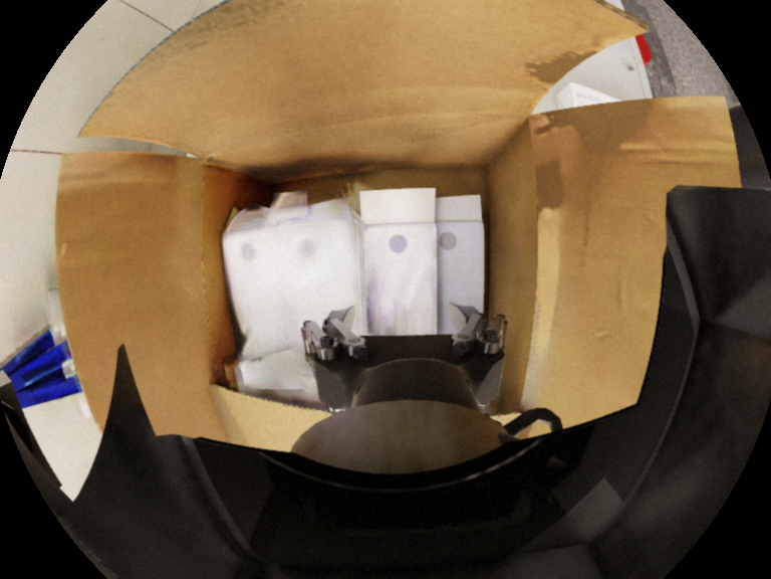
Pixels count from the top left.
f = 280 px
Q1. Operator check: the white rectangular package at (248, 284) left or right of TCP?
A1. left

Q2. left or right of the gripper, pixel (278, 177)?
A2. left

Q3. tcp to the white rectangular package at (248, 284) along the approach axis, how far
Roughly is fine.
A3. 3 cm

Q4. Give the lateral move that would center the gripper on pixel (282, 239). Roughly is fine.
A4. 12 cm to the left

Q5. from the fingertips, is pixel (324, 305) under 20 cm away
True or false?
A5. true

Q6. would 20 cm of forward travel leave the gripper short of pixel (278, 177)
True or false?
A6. false

